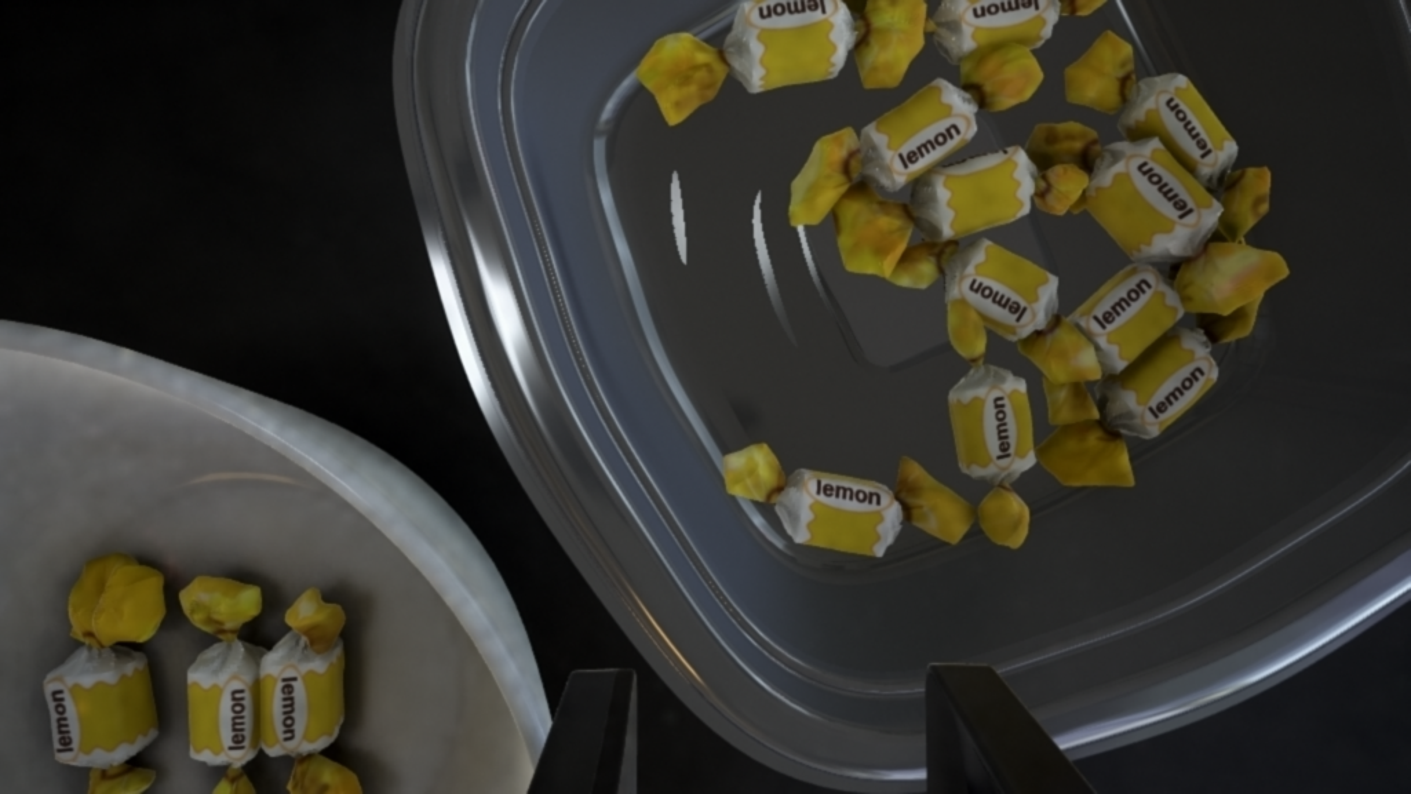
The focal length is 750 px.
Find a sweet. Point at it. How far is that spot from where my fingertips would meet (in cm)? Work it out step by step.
Where the fingertips would meet: at (783, 751), depth ≈ 8.5 cm
Sweet: at (976, 405), depth ≈ 15.9 cm
Forward = object depth - fingertip depth = 15.9 - 8.5 = 7.4 cm
Right of the fingertips ≈ 4.8 cm
Down from the fingertips ≈ -3.8 cm
Straight-line distance = √(forward² + right² + down²) = √(7.4² + 4.8² + (-3.8)²) = 9.6 cm
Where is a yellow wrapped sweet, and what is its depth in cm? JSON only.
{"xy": [215, 672], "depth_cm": 15.4}
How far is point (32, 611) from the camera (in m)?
0.16
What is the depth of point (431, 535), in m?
0.10
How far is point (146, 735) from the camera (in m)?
0.16
